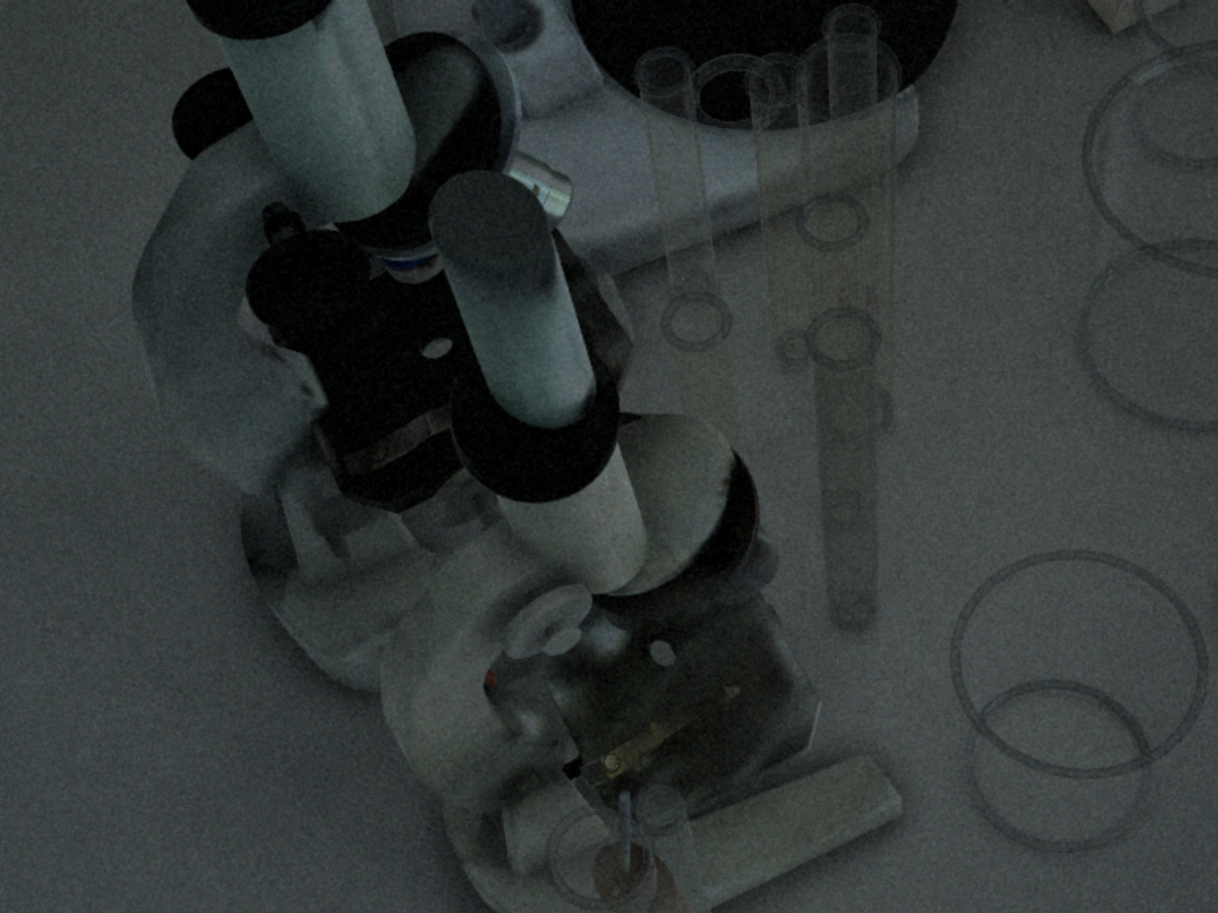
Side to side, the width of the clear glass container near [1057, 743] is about 0.06 metres.
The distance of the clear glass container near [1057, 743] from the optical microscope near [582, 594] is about 0.21 metres.
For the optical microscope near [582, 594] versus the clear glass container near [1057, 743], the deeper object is the clear glass container.
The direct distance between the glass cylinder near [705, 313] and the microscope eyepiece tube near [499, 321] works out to 0.16 metres.
